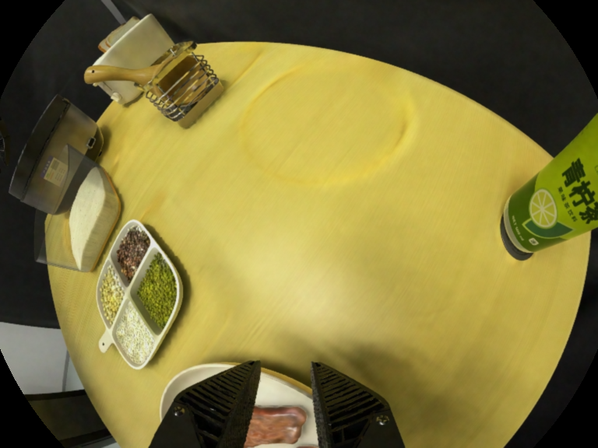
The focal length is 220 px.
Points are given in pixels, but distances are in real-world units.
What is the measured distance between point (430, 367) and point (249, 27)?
755mm

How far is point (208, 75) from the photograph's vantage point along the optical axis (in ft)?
0.862

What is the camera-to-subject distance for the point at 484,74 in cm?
25.9

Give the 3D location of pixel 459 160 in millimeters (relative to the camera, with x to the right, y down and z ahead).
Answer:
(170, -67, 187)

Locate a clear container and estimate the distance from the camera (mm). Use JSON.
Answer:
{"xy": [75, 243], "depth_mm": 212}

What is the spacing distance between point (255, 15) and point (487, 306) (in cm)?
69.0

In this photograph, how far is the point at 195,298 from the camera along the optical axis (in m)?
0.209

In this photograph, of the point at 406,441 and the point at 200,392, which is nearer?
the point at 200,392

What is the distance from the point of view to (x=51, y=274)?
33.1 centimetres

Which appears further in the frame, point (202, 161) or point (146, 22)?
point (146, 22)

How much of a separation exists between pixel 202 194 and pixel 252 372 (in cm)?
21.0

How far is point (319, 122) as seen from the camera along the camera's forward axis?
23.9 centimetres

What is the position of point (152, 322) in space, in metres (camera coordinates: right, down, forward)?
(-0.167, 0.112, 0.199)

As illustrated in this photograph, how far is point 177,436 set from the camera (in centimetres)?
4.2

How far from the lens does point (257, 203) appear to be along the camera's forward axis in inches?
8.83

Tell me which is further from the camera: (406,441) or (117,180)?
(117,180)

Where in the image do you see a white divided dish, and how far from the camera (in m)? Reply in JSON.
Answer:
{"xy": [139, 274], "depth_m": 0.217}

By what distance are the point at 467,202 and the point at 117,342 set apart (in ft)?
1.461

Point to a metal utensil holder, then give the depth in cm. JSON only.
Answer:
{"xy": [189, 113], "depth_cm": 27.9}

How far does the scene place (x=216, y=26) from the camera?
0.458 meters
